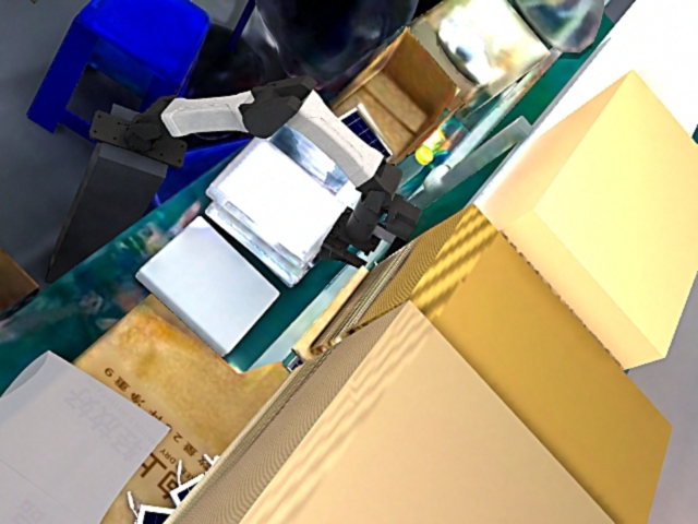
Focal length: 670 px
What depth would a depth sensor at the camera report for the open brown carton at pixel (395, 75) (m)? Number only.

1.93

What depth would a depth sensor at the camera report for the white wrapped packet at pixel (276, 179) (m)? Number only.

1.43

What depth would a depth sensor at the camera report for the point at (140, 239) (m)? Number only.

1.36

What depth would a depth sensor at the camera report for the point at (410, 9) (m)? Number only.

2.27

